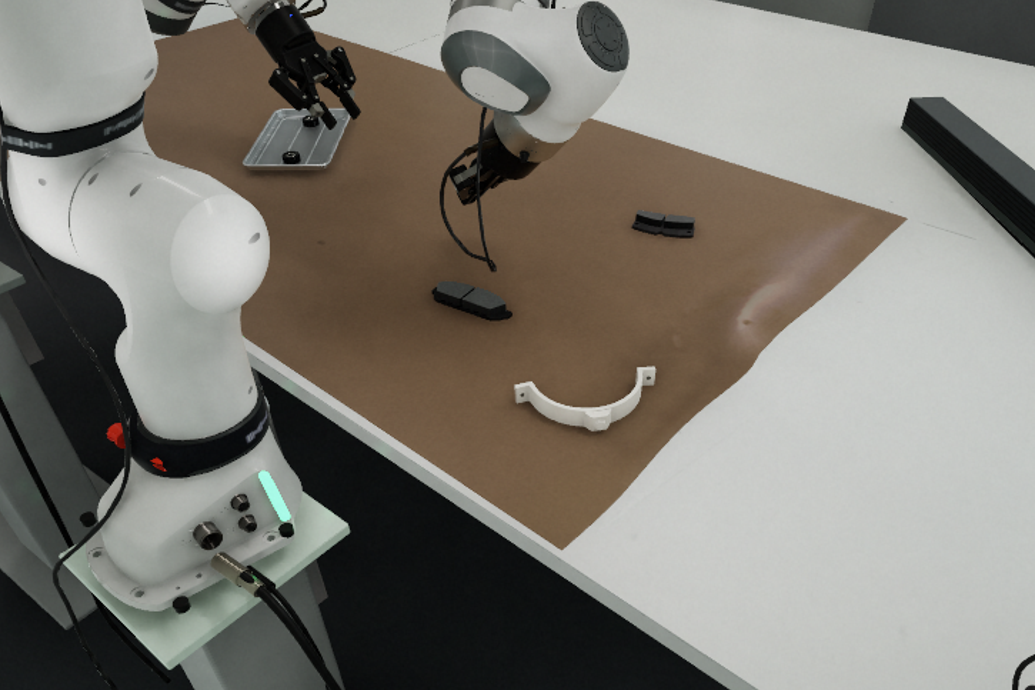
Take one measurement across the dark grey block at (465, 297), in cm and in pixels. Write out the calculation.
True span ≈ 10.7 cm
Edge pixels: (435, 287), (512, 313)
Apparent span = √((512 − 435)² + (313 − 287)²) = 81 px
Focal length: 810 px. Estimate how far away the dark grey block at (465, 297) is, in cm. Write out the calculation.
Depth = focal length × true span / apparent span = 810 × 10.7 / 81 = 107.0 cm
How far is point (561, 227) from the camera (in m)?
1.176
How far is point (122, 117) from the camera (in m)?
0.628
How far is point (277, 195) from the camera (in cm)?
126.0
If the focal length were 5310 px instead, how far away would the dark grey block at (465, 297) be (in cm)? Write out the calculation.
Depth = focal length × true span / apparent span = 5310 × 10.7 / 81 = 701.4 cm
